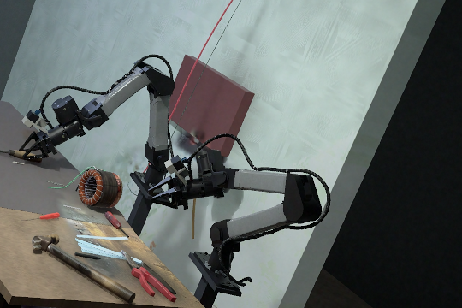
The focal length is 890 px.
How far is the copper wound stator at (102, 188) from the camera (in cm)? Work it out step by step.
Real span ≈ 13.1 cm
Edge pixels: (78, 185), (122, 191)
Span in the image = sqrt((122 - 78)^2 + (191 - 185)^2) = 44 px
Distance = focal length * real span / span in the image = 890 * 13.1 / 44 = 265.0 cm
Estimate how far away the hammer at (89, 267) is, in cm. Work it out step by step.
Real span ≈ 29.0 cm
Edge pixels: (35, 236), (134, 292)
Span in the image = sqrt((134 - 35)^2 + (292 - 236)^2) = 114 px
Distance = focal length * real span / span in the image = 890 * 29.0 / 114 = 226.4 cm
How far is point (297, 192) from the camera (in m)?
2.291
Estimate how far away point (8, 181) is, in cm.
255.6
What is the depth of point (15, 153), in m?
2.770
